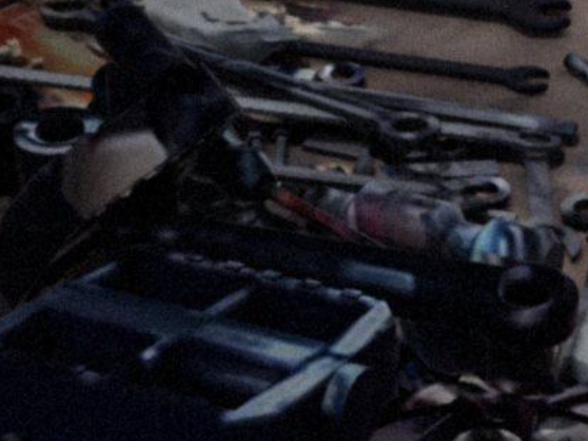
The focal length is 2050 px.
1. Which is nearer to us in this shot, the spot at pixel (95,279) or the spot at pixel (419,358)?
Closer: the spot at pixel (95,279)
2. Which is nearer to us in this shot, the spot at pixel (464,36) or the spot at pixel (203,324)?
Closer: the spot at pixel (203,324)
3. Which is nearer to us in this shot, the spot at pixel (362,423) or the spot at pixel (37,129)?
Closer: the spot at pixel (362,423)
